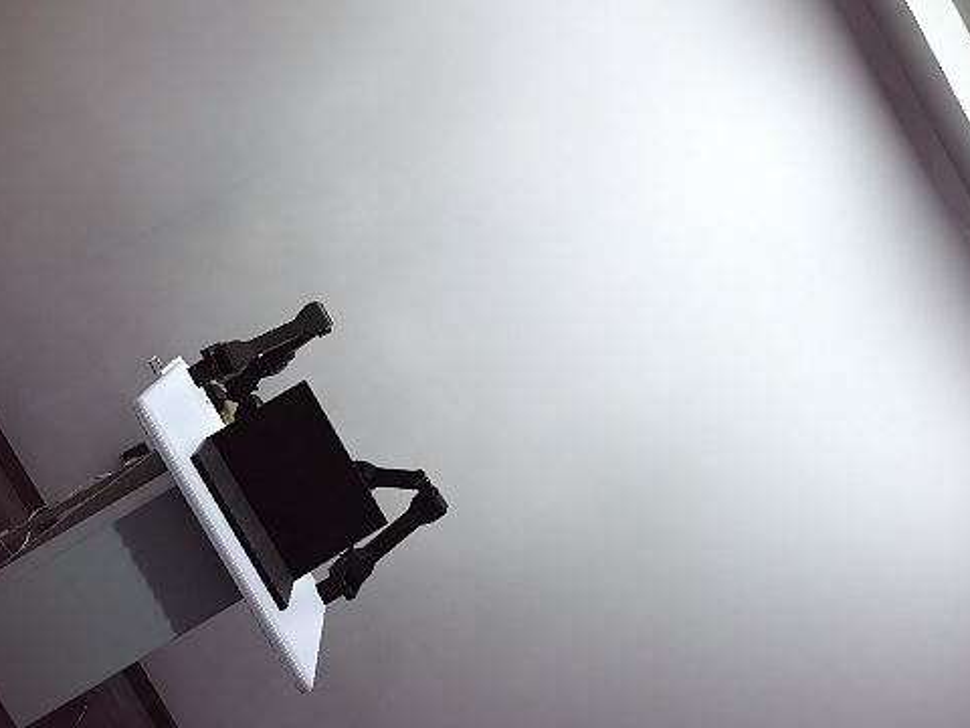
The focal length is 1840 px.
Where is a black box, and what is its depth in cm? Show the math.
Location: (267, 498)
Edge pixels: (245, 414), (330, 559)
Size in the image = sqrt((330 - 245)^2 + (559 - 414)^2) = 168 px
True size: about 38.0 cm
Depth = focal length * true size / size in the image = 1840 * 38.0 / 168 = 416.2 cm
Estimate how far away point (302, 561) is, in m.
4.13
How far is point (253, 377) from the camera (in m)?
4.77
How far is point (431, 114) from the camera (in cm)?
532.5
